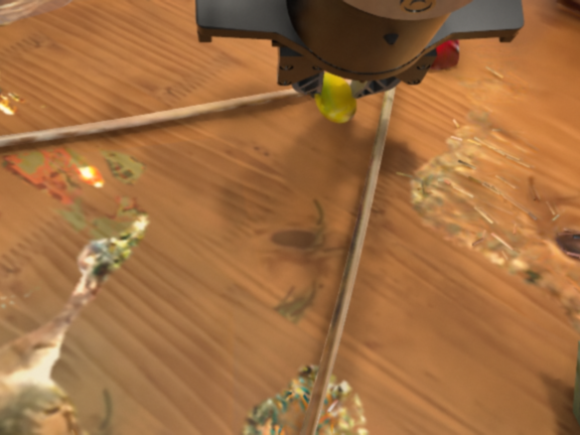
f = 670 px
<question>distance from camera to the spot at 445,321, in cm?</question>
<answer>31.2</answer>
<question>Could you estimate how much farther the wooden skewer at 145,120 is from the camera than the spot at 270,3, in cm?</question>
<answer>10.3</answer>
<question>From the camera's viewpoint, is the spot at 108,175 closer in than the spot at 260,345? True or false?</question>
<answer>false</answer>
<question>Does the spot at 408,24 or the spot at 529,329 sit farther from the camera?</question>
<answer>spot at 529,329</answer>
<question>how far away is the spot at 413,339 from the camera in this shot
In cm, please.</question>
<answer>30.6</answer>
<question>Let me check the distance from the wooden skewer at 145,120 to the spot at 413,339. In cm, please.</question>
<answer>19.5</answer>
